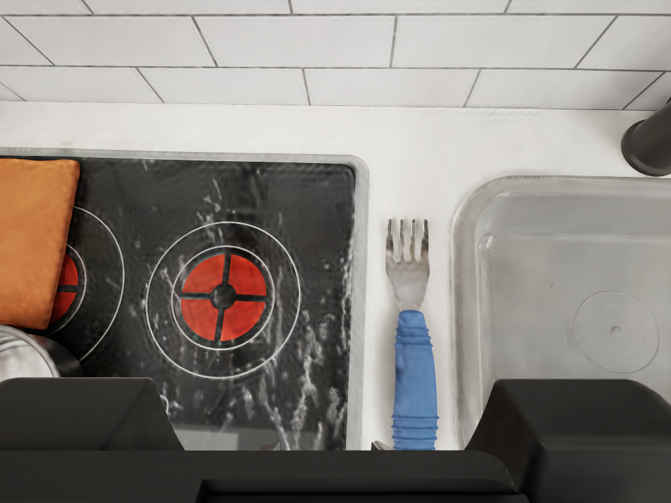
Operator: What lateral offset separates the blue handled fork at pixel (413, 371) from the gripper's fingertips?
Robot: Best guess: 44 mm right.
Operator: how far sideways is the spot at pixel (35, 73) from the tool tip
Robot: Roughly 178 mm left.
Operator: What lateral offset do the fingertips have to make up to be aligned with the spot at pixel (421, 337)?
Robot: About 50 mm right.
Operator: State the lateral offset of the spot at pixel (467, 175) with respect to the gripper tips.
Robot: 88 mm right or so.
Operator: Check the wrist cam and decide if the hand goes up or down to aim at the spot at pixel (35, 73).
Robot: Looks like up.
